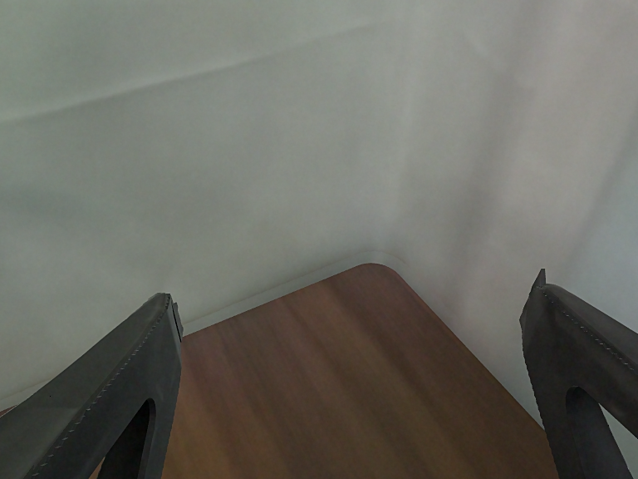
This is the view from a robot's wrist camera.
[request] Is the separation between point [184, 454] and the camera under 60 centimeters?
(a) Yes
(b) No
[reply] a
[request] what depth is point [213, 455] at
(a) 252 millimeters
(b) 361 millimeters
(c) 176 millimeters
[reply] a
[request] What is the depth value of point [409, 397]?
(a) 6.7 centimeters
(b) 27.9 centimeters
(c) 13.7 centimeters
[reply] b
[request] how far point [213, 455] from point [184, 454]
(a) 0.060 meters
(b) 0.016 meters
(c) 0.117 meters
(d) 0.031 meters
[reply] b
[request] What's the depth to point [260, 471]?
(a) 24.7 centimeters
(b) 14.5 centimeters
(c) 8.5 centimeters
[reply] a
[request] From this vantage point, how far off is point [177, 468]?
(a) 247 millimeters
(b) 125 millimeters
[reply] a
